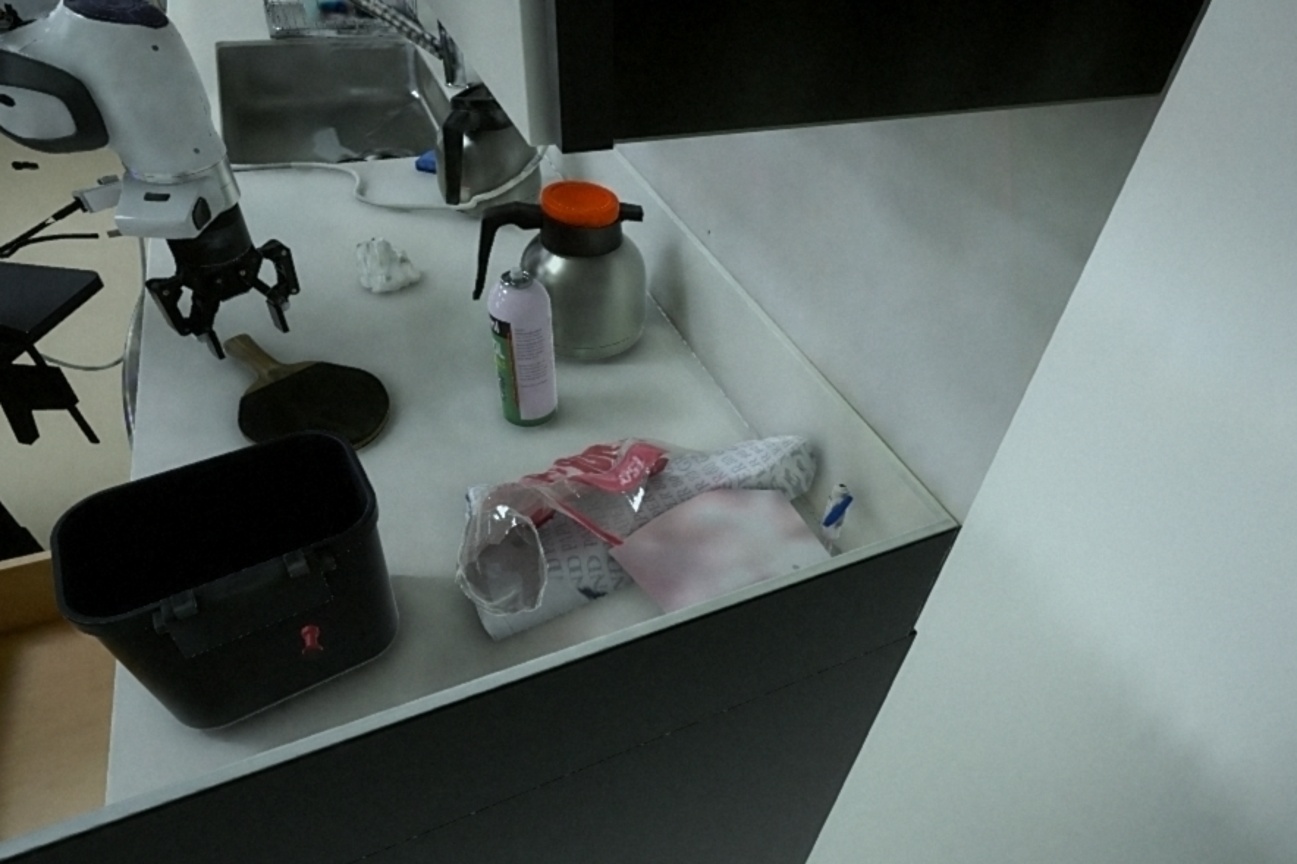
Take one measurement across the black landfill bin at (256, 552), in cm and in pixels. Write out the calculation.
True size ≈ 19.4 cm
Edges: (190, 463), (264, 709)
Size in the image = √((264 - 190)² + (709 - 463)²) = 257 px
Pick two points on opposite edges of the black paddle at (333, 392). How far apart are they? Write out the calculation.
True size ≈ 15.3 cm
Edges: (248, 388), (388, 396)
Size in the image = √((388 - 248)² + (396 - 388)²) = 140 px
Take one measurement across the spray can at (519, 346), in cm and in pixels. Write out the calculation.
True size ≈ 6.1 cm
Edges: (494, 350), (553, 343)
Size in the image = √((553 - 494)² + (350 - 343)²) = 59 px
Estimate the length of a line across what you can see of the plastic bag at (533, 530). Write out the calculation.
True size ≈ 20.5 cm
Edges: (460, 586), (657, 438)
Size in the image = √((657 - 460)² + (586 - 438)²) = 246 px
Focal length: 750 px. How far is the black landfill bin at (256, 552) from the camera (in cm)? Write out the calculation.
Depth = focal length × true size / size in the image = 750 × 19.4 / 257 = 56.6 cm
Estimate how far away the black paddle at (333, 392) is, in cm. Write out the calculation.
Depth = focal length × true size / size in the image = 750 × 15.3 / 140 = 82.0 cm
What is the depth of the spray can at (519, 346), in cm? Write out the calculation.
Depth = focal length × true size / size in the image = 750 × 6.1 / 59 = 77.5 cm
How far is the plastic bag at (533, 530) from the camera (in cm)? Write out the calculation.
Depth = focal length × true size / size in the image = 750 × 20.5 / 246 = 62.5 cm
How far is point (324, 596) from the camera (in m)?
0.516
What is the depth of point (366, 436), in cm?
81.1
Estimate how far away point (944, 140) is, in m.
0.521
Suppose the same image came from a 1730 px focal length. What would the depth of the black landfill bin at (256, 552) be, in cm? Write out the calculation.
Depth = focal length × true size / size in the image = 1730 × 19.4 / 257 = 130.6 cm
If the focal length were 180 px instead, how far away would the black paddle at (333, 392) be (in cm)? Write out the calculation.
Depth = focal length × true size / size in the image = 180 × 15.3 / 140 = 19.7 cm
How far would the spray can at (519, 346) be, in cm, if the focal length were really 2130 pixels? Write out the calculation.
Depth = focal length × true size / size in the image = 2130 × 6.1 / 59 = 220.2 cm
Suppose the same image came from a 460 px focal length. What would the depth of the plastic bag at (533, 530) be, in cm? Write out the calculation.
Depth = focal length × true size / size in the image = 460 × 20.5 / 246 = 38.3 cm
